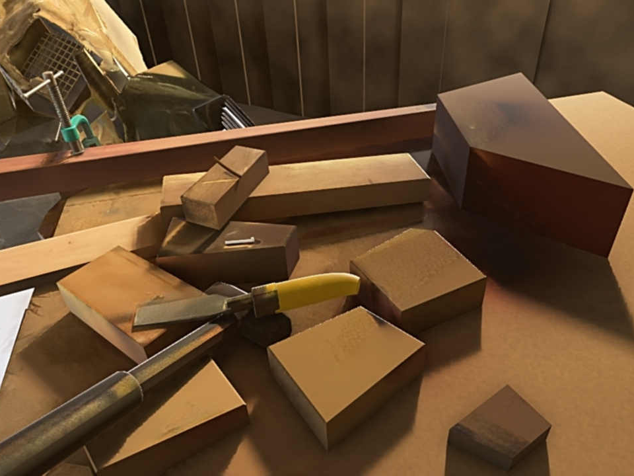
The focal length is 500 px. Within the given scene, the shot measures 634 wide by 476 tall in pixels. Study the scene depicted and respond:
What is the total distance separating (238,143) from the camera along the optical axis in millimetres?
767

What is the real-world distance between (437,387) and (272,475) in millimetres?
159

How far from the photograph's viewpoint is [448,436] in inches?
15.77

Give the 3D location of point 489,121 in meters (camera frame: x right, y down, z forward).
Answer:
(0.225, -0.152, 0.655)

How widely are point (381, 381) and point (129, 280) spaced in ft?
0.908

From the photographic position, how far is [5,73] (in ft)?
4.647

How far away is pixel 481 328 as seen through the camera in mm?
490

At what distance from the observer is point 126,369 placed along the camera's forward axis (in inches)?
18.51

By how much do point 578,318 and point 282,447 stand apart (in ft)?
1.024

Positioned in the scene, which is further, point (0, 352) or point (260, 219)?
point (0, 352)

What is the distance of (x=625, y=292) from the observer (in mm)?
519

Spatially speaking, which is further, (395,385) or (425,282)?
(425,282)

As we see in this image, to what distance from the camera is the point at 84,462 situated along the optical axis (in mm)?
397

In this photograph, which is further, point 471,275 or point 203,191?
point 203,191

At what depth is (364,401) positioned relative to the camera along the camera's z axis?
0.398m

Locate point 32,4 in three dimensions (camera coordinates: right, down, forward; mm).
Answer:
(-782, -641, 1350)

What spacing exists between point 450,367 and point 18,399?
39.4 cm

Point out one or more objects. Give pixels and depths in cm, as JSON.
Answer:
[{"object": "long reddish brown wooden plank", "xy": [121, 159], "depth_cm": 74.1}, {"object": "long wooden block", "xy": [385, 188], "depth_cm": 64.4}, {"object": "chisel", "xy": [275, 303], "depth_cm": 46.5}, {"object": "hammer", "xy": [63, 432], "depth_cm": 32.1}]
